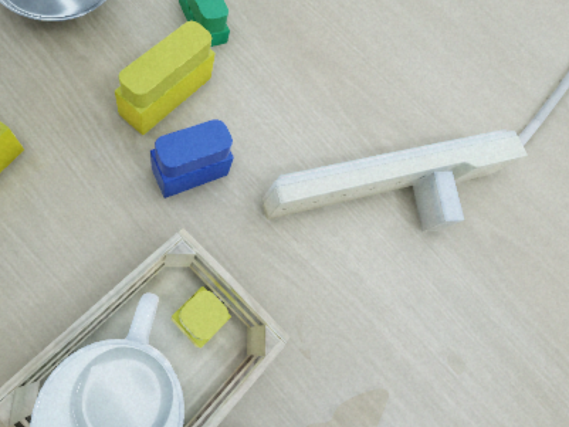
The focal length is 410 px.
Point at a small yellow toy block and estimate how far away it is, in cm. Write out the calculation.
Location: (192, 321)
Endpoints: (185, 301), (216, 331)
Apparent size = sqrt((216 - 185)^2 + (331 - 301)^2) = 43 px
True size: about 2.9 cm
Depth = focal length * true size / apparent size = 410 * 2.9 / 43 = 27.7 cm
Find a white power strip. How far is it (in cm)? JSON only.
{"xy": [485, 151], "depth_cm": 38.7}
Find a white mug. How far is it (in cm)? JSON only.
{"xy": [105, 393], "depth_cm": 28.3}
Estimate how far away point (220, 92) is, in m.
0.406
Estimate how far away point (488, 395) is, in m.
0.360
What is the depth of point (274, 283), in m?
0.354
